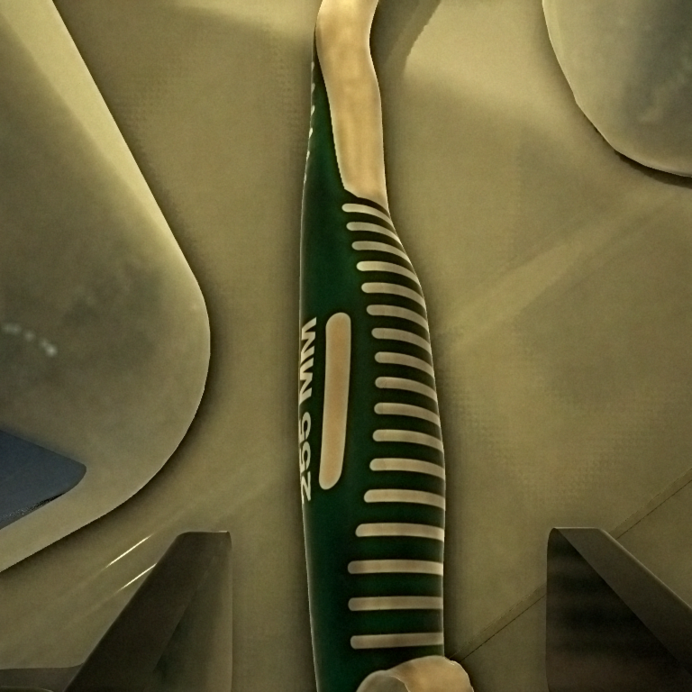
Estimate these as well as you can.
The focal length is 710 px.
> Looking at this photo, what's the depth of point (686, 537)? Measure in cm. Roughly is fine.
12
> Is point (605, 312) nearer the camera than point (257, 16) is? (Y/N)
Y.
> Point (223, 524) vs point (198, 164): is the first one farther from the camera? (Y/N)
N.
> What distance is point (460, 261) from the camera at? Measure in cm. Roughly is fine.
15
> Need depth of point (661, 241) from the camera. Measure in cm. Roughly is fine.
14
